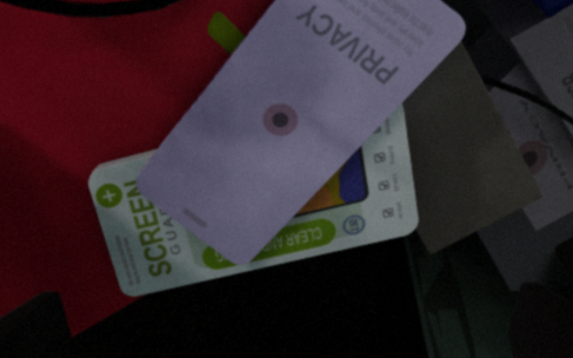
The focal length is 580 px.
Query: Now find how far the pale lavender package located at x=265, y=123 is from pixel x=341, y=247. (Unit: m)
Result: 0.076 m
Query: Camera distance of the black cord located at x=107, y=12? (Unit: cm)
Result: 17.5 cm
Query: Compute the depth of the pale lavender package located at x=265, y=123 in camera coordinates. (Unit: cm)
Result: 24.2 cm
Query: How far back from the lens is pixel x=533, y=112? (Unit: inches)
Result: 26.1 in
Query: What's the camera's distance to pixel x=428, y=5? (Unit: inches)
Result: 8.4 in
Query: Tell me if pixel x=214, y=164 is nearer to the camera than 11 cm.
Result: no
